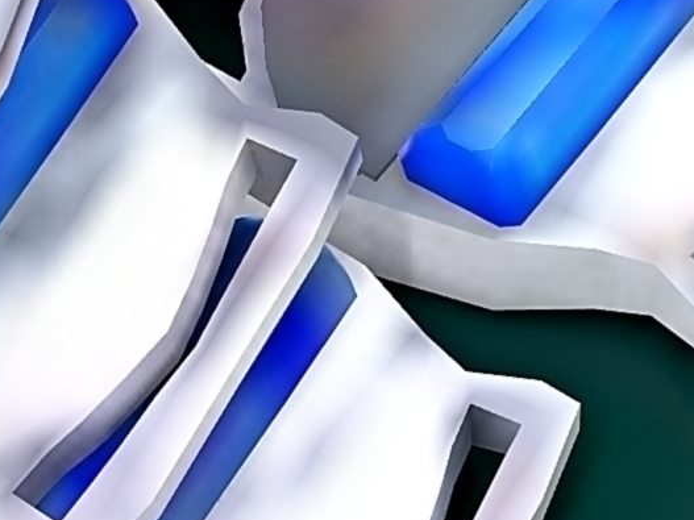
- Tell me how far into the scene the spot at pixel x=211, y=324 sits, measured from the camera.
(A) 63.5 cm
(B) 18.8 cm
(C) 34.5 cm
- B
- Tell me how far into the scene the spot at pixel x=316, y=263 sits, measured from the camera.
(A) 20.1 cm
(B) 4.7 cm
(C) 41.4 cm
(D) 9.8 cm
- A
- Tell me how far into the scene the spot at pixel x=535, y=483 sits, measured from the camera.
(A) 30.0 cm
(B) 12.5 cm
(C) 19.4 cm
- C
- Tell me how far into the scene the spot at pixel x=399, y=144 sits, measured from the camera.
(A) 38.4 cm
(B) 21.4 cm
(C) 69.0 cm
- B
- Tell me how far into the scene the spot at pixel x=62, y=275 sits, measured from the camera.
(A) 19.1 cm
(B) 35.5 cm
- A
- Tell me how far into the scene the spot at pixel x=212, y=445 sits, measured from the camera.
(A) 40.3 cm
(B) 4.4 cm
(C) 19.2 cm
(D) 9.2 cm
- C
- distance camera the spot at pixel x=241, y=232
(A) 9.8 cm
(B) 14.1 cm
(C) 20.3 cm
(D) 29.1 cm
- C
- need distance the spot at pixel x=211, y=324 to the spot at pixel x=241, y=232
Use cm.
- 1.7 cm
